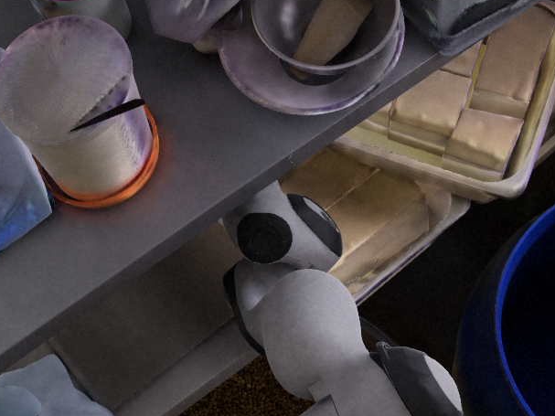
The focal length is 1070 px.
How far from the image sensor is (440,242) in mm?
2370

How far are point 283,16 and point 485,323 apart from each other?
53.5 cm

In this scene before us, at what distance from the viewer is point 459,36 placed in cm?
126.2

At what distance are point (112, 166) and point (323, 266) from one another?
1.207 feet

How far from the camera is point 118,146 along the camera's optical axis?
114.5 centimetres

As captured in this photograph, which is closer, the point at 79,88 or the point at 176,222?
the point at 79,88

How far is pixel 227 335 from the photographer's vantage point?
1624 millimetres

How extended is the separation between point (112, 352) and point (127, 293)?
98mm

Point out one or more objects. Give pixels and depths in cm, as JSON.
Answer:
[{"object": "white tub", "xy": [78, 93], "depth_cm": 109.7}]

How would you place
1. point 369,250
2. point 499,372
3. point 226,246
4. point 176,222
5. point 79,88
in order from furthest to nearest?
point 226,246 → point 369,250 → point 499,372 → point 176,222 → point 79,88

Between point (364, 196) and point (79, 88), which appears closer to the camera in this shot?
point (79, 88)

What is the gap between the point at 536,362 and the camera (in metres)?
1.925

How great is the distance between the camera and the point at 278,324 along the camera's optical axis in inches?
44.62

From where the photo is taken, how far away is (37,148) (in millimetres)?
1114

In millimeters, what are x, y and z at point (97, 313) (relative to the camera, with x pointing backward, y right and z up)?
(-1658, -276, -162)

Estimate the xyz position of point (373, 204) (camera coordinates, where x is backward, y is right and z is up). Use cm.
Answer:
(-157.6, 14.2, 0.5)

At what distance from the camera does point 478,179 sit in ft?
5.057

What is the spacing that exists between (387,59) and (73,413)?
0.690 meters
